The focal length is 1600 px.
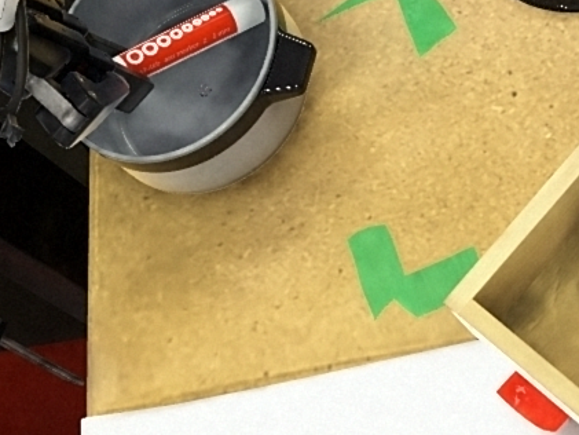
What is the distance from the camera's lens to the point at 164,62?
81.9cm

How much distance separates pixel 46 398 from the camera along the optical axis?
1.678 meters

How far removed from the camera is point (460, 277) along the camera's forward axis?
77.4 cm

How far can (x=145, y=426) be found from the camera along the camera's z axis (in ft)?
2.631

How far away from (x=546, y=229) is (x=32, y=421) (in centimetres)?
114.6

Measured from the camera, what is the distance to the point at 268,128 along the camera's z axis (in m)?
0.808

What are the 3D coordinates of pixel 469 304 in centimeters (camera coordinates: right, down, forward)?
(6.6, 3.2, 59.9)

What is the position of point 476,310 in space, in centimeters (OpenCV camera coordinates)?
(6.9, 3.4, 59.8)

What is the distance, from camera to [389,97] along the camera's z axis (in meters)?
0.820

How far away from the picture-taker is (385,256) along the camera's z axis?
0.791 m

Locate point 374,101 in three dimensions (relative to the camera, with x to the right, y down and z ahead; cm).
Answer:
(4.3, -5.9, 82.2)

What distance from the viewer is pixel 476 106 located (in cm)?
80.1

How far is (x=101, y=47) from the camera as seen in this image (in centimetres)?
80.4
